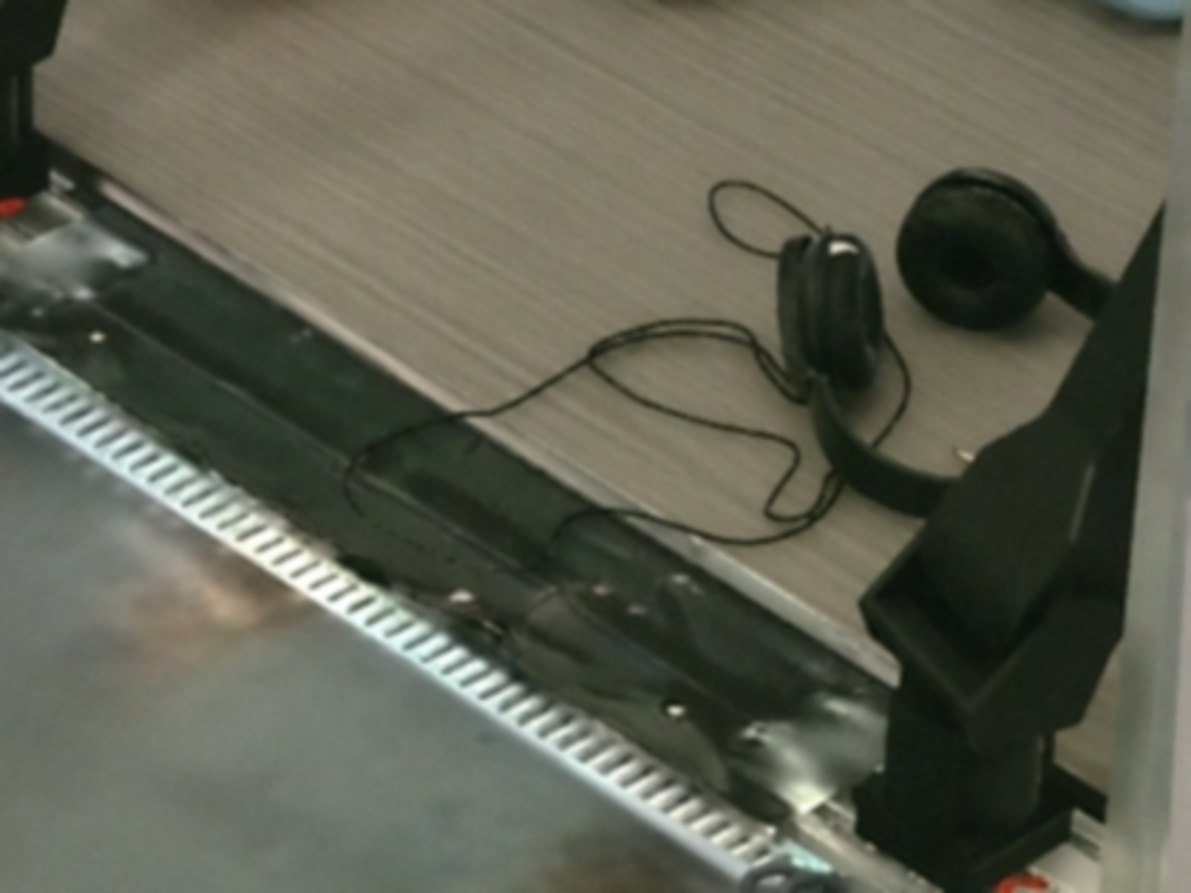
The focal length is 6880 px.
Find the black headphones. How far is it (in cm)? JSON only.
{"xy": [962, 259], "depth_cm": 297.0}
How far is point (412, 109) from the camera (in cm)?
312.9
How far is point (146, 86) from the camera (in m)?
3.14
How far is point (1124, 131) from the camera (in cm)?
312.2
